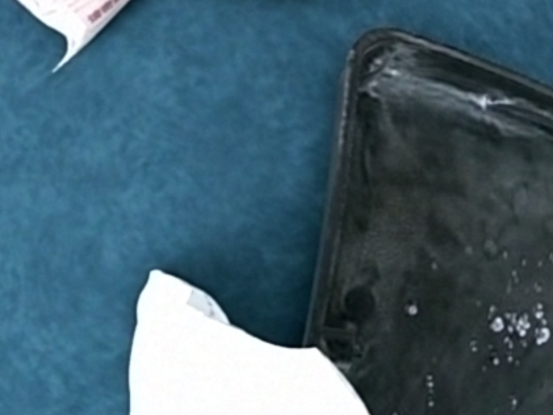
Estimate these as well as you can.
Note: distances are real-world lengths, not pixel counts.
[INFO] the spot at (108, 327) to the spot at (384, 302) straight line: 0.133 m
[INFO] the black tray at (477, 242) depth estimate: 0.231 m
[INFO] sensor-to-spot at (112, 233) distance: 0.209 m
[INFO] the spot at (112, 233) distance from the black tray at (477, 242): 0.181 m
